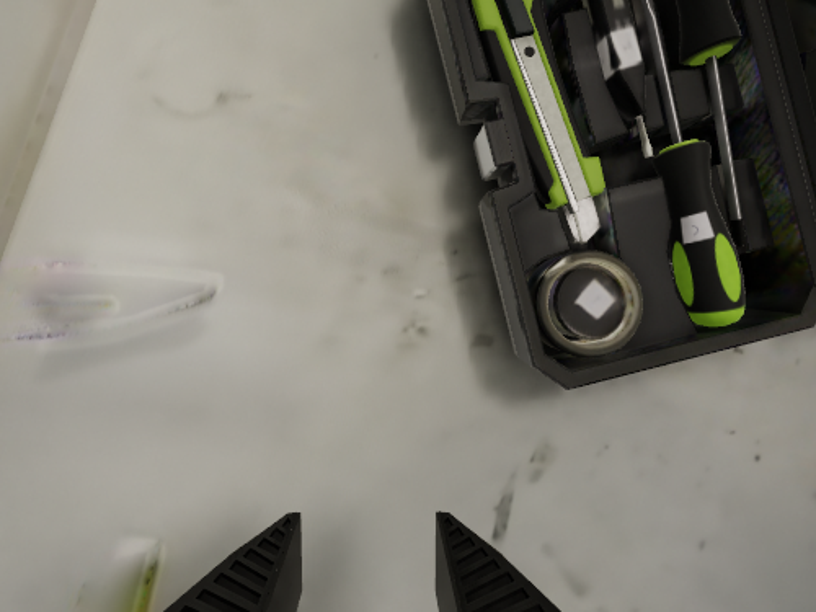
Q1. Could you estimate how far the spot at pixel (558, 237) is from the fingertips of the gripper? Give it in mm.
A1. 157 millimetres.

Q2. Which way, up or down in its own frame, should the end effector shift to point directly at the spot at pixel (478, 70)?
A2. Up.

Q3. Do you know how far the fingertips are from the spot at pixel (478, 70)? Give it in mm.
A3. 207 millimetres.

